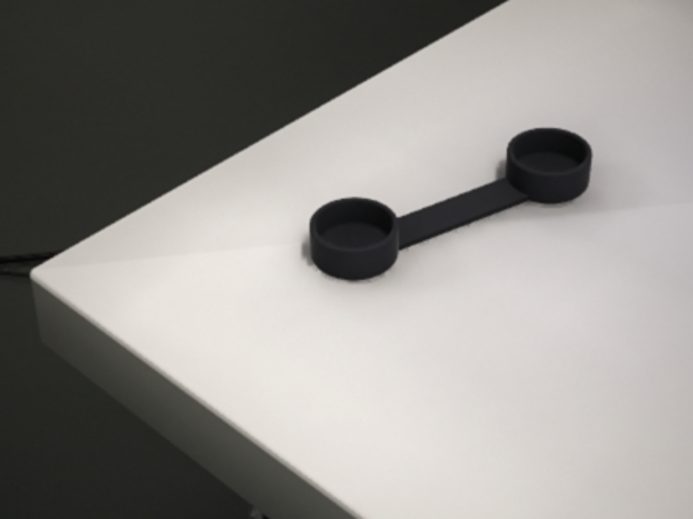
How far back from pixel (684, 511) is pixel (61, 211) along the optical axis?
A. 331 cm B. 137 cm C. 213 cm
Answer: B.
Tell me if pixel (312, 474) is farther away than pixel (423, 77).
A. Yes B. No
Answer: B.
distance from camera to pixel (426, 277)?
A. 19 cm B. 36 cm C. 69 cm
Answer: B.
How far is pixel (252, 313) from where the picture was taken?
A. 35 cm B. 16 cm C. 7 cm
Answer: A.
